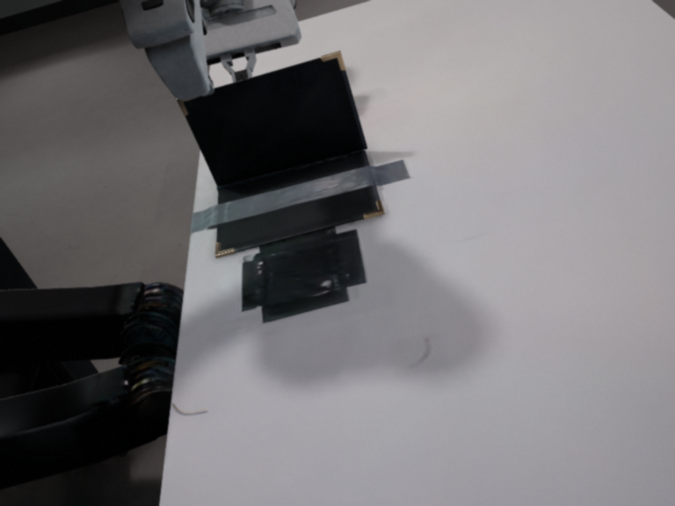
what is distance of point (x=485, y=498) to the camera
[A] 59.8 cm
[B] 114.6 cm
Answer: A
what is distance of the black rectangular cover at pixel (x=235, y=237) to the camera
[A] 166.4 cm
[B] 55.8 cm
[C] 96.3 cm
Answer: C
what is distance of point (x=140, y=18) to the camera
[A] 142.4 cm
[B] 289.7 cm
[C] 589.4 cm
[D] 70.0 cm
Answer: D
